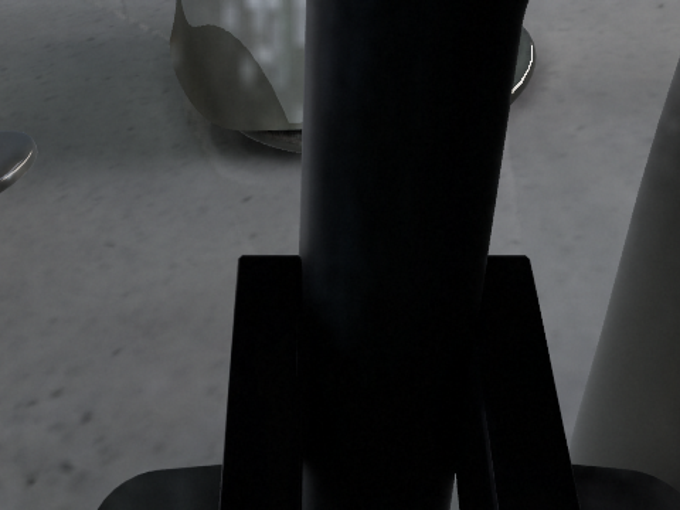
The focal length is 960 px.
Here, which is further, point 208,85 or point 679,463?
point 208,85

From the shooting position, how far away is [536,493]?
0.085 m

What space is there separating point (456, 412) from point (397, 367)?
0.43 inches

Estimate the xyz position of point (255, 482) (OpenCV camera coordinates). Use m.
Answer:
(-0.008, 0.020, 0.085)

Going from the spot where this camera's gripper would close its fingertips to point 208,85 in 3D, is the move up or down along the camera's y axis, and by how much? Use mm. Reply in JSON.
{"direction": "up", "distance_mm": 73}

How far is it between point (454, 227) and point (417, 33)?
0.019m

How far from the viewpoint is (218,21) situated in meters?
0.357

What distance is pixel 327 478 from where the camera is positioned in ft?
0.352

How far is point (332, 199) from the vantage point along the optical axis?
0.090 meters

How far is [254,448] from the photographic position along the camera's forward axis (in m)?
0.088

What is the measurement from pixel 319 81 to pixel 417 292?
2.2 centimetres

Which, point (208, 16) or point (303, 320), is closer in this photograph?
point (303, 320)

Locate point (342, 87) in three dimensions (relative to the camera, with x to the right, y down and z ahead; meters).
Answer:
(0.000, -0.015, 0.084)

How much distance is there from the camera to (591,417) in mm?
145

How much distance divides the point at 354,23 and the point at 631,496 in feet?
0.161

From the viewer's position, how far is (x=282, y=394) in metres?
0.092

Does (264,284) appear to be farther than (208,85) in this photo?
No

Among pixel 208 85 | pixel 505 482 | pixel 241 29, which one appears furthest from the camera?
pixel 208 85

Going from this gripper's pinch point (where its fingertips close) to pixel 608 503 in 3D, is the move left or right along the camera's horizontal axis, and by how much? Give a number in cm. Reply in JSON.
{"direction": "right", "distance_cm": 2.0}

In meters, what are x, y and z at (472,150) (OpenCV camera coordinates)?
(0.012, -0.009, 0.086)

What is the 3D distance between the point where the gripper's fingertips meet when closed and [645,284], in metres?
0.036

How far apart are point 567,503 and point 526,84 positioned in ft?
1.062

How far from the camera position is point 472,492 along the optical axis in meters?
0.099

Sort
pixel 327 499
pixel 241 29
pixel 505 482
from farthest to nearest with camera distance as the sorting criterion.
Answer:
pixel 241 29, pixel 327 499, pixel 505 482

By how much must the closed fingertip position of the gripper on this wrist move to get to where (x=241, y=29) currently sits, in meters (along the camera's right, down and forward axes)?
(-0.041, -0.090, 0.238)

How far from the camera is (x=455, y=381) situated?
0.101 m
